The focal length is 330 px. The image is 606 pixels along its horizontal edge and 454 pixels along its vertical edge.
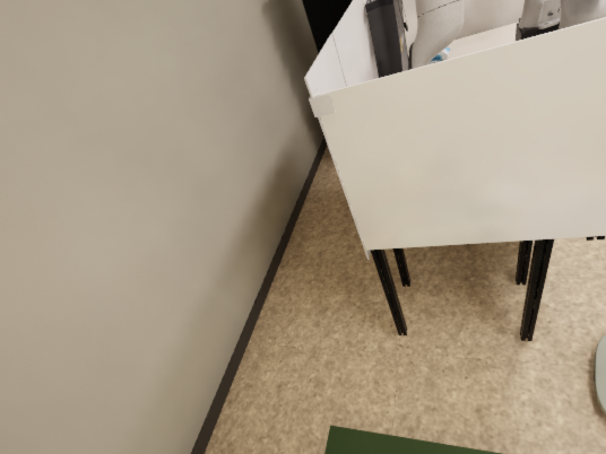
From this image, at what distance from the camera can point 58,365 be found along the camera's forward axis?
1026 mm

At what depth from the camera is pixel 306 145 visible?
288.7 cm

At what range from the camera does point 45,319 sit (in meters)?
1.017

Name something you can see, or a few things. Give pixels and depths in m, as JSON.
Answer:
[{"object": "dark grey container", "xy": [395, 54], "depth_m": 1.455}]

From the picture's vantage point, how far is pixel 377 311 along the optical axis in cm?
169.9

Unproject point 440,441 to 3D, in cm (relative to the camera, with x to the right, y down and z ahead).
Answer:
(52.9, 82.6, 116.7)

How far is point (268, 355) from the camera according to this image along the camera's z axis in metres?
1.749

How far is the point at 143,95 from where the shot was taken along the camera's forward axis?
4.727 ft

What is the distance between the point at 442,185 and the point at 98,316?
1199 mm

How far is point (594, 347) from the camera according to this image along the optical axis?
1.205 metres

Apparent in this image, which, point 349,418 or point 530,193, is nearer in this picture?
point 530,193

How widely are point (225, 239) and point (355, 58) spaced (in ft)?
3.517

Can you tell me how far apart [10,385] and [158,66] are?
1.303 meters

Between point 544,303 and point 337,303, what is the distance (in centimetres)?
99.6

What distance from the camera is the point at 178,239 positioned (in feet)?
4.952

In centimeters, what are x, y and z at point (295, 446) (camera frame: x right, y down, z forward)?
(-3.0, 95.8, 134.8)

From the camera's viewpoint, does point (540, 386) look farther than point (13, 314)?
Yes

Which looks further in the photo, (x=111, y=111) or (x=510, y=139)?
(x=111, y=111)
